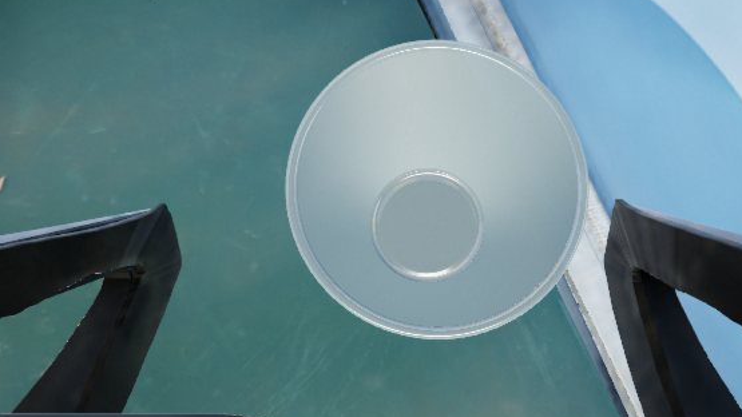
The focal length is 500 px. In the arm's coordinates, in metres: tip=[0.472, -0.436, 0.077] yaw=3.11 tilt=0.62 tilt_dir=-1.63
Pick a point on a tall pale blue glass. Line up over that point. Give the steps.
Tall pale blue glass: pixel (381, 173)
Going straight down, the gripper lands at: (406, 256)
Gap right in the image ≈ -0.011 m
Gap up in the image ≈ 0.040 m
Image right, in the arm's axes = (cos(yaw), sin(yaw)) = (cos(3.11), sin(3.11)) = (-1.000, 0.032)
Image up, in the arm's axes = (-sin(yaw), cos(yaw)) = (-0.032, -1.000)
Move = gap right · image right + gap up · image up = -0.011 · (-1.000, 0.032) + 0.040 · (-0.032, -1.000) = (0.010, -0.040) m
New position = tip + move = (0.472, -0.436) + (0.010, -0.040) = (0.482, -0.476) m
Distance to move = √(0.010² + (-0.040)²) = 0.041 m
Already lined up (within 0.02 m)? 0.041 ≥ 0.02, so no
